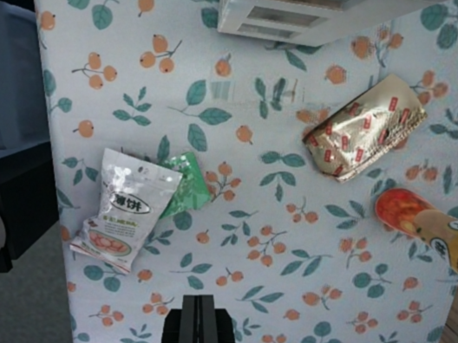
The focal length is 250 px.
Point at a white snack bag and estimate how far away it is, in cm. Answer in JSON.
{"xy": [135, 184], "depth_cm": 36.2}
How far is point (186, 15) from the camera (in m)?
0.345
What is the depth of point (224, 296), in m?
0.464
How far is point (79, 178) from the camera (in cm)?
40.0
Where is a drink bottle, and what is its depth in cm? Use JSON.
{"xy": [454, 236], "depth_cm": 29.6}
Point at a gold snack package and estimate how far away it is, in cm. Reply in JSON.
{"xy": [352, 133], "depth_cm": 35.7}
